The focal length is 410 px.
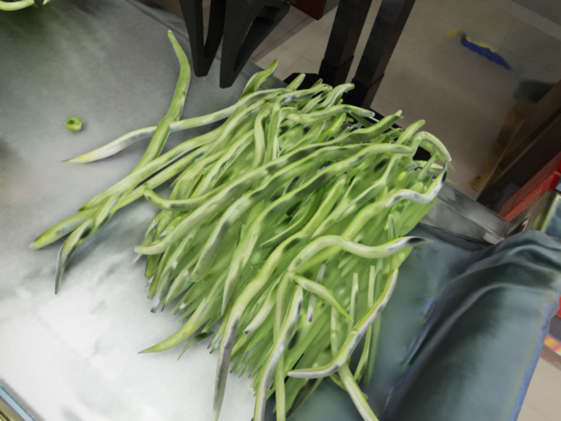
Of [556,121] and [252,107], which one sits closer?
[252,107]

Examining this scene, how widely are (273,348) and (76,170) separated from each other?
23.6 cm

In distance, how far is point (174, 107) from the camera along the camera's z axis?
399mm

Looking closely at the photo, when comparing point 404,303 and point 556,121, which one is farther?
point 556,121

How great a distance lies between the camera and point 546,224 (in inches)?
13.05

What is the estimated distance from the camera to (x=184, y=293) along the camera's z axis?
321 millimetres

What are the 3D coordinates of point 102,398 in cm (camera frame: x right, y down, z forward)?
(-11.9, 12.5, 27.6)

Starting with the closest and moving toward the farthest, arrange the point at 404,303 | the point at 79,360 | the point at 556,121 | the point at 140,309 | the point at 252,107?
the point at 79,360 → the point at 140,309 → the point at 404,303 → the point at 252,107 → the point at 556,121

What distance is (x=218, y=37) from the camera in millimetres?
338

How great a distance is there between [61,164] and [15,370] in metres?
0.171

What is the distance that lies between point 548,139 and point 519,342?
1.356 m

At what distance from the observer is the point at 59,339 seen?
0.291 meters

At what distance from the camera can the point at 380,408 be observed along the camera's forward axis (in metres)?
0.286

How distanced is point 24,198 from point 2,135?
73 mm

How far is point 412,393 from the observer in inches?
10.68

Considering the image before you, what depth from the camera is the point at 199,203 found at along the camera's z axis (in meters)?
0.316

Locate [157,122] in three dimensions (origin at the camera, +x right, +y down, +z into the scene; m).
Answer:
(-0.119, -0.085, 0.401)

